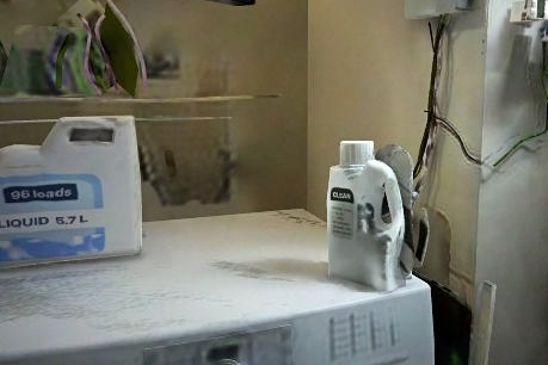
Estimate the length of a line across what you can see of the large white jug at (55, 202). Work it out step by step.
Actual span ≈ 25.0 cm
Endpoints: (55, 124), (56, 262)
Apparent span = √((56 - 55)² + (262 - 124)²) = 138 px
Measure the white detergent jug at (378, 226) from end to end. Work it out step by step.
Actual span ≈ 22.4 cm
Endpoints: (378, 150), (378, 289)
Apparent span = 289 - 150 = 139 px
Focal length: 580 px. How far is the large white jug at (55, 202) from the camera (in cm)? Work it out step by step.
Distance from the camera = focal length · actual span / apparent span = 580 · 25.0 / 138 = 105.1 cm
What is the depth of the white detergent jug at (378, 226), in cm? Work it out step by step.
Distance from the camera = focal length · actual span / apparent span = 580 · 22.4 / 139 = 93.5 cm
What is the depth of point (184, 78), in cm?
160.2
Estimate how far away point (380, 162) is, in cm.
92.4
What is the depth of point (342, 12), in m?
1.507
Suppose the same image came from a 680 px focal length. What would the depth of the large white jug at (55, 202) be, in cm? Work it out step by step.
Distance from the camera = focal length · actual span / apparent span = 680 · 25.0 / 138 = 123.2 cm
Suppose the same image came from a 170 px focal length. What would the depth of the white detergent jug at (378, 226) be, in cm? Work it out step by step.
Distance from the camera = focal length · actual span / apparent span = 170 · 22.4 / 139 = 27.4 cm
